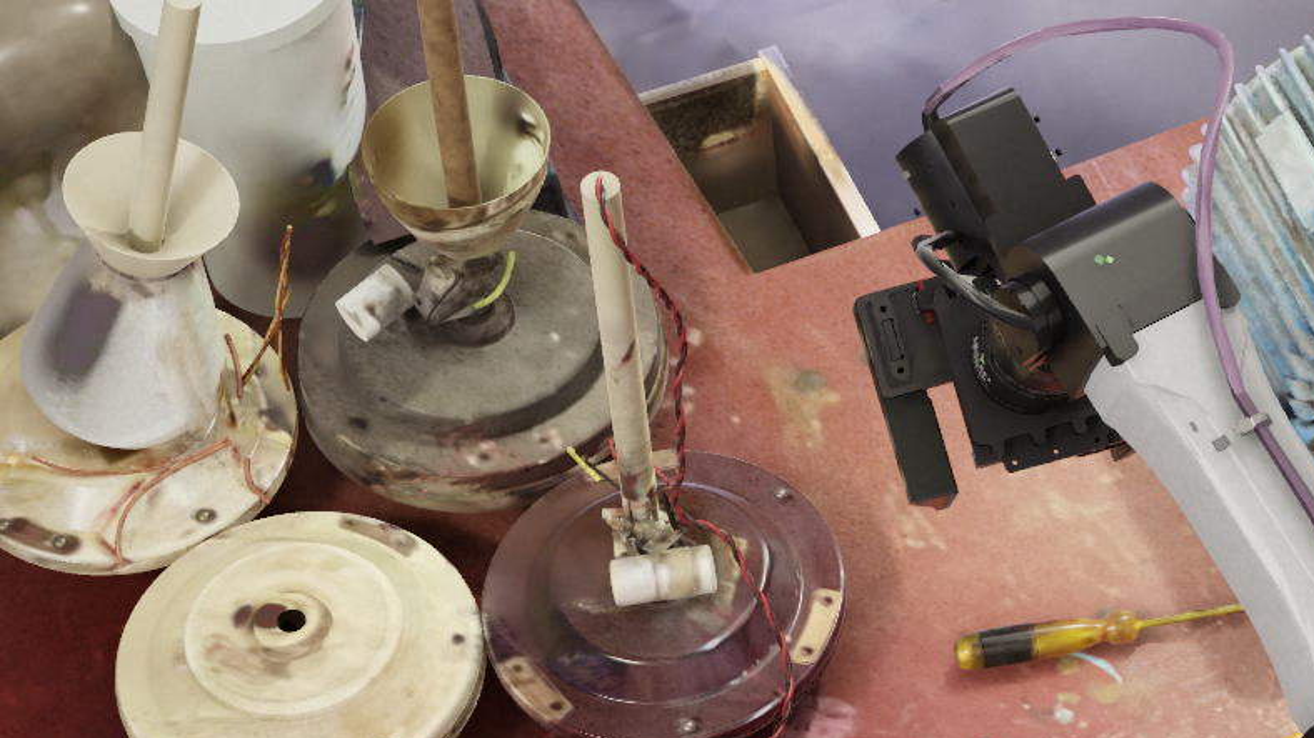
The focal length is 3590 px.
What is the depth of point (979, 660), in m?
2.043
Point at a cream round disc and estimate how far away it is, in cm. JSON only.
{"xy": [277, 700], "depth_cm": 196.9}
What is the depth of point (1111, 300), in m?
1.483
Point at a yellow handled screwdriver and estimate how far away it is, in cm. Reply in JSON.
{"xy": [996, 653], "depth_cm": 204.2}
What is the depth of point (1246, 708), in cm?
203.1
